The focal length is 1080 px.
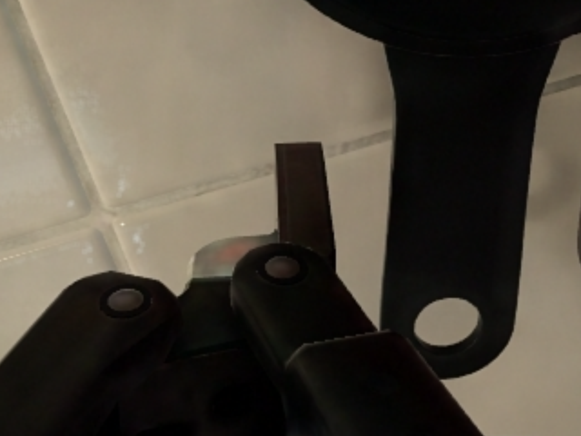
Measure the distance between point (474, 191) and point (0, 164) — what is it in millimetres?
107

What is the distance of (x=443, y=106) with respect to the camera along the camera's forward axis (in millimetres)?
164

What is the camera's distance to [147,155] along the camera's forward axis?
23.0cm

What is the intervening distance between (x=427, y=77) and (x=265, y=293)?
5.4cm

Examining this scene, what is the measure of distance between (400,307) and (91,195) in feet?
0.27

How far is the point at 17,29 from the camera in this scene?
217mm

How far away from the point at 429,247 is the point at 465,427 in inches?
3.27

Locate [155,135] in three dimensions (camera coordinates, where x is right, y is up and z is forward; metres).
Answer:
(-0.029, 0.017, 0.228)

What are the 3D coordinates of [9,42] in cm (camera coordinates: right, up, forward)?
(-5.7, 3.6, 21.7)

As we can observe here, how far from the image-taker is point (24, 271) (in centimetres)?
24.1

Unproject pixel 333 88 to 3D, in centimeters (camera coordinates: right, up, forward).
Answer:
(0.9, 2.7, 22.5)

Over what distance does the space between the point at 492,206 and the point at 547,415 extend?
109 mm

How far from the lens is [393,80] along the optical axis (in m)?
0.16

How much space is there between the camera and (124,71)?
22.1 cm

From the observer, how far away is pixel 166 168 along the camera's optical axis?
9.10 inches

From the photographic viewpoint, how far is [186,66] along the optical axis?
221 mm

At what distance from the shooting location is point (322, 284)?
0.408 feet
